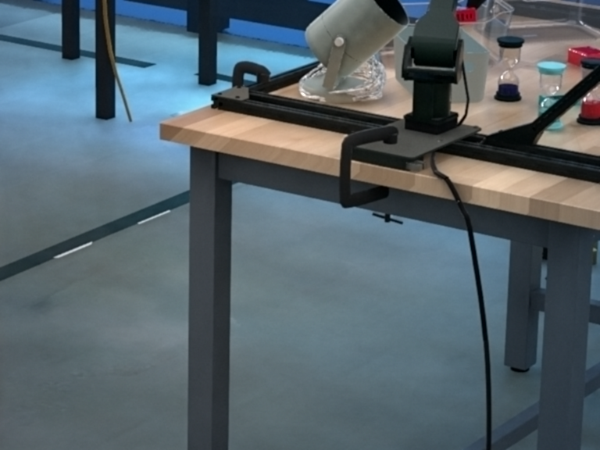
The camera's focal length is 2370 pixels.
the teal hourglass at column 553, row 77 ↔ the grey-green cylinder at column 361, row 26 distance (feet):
1.1
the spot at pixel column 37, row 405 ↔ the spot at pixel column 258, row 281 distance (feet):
2.9
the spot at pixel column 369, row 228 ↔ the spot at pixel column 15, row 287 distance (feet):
3.1
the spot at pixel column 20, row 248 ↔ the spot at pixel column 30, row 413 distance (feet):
3.4
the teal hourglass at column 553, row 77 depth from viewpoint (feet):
12.2
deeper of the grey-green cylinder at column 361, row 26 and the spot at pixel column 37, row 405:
spot at pixel column 37, row 405
